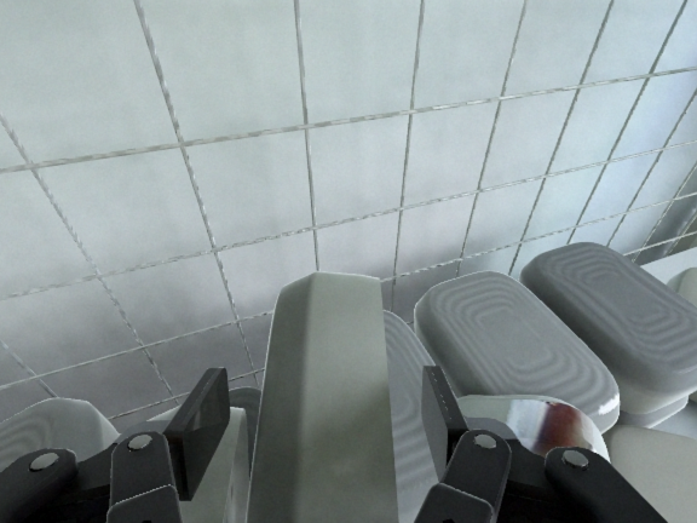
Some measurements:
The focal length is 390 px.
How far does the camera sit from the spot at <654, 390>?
Around 228 mm

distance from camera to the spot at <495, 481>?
Around 81 mm

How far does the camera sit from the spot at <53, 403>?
Around 214 mm

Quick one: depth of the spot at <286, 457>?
Around 117 mm

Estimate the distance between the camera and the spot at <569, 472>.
Around 83 mm

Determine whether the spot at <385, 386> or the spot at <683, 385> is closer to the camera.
The spot at <385, 386>

